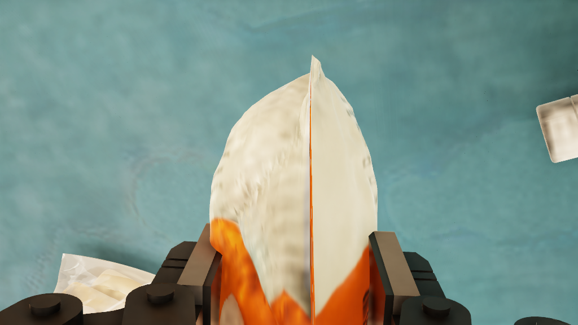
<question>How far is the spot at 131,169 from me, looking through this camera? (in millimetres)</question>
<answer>Approximately 459 mm.</answer>
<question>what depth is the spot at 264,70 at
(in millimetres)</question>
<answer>Approximately 404 mm.</answer>
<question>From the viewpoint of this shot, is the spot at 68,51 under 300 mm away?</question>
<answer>no</answer>
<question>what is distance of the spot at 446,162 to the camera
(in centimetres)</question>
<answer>That's 39.5 cm.</answer>
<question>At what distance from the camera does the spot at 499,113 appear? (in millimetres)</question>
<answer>375 mm from the camera.</answer>
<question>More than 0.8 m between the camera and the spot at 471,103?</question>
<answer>no</answer>
